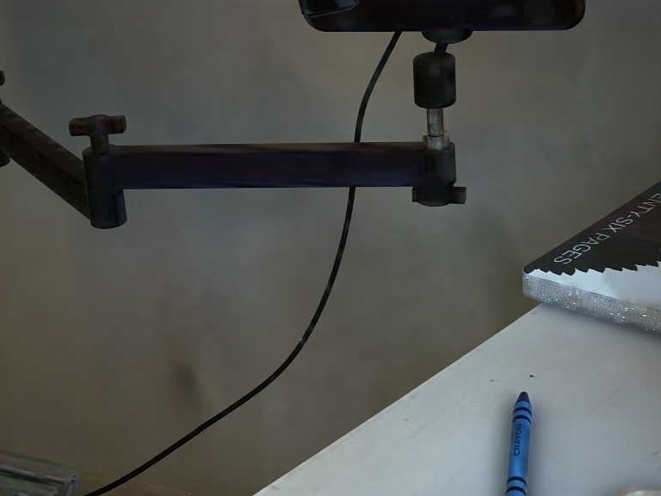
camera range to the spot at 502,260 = 5 ft
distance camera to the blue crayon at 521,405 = 2 ft
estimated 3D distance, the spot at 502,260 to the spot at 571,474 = 3 ft
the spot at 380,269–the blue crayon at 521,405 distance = 3 ft
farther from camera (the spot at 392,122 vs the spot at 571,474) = The spot at 392,122
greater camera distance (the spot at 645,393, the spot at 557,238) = The spot at 557,238
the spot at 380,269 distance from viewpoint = 5 ft
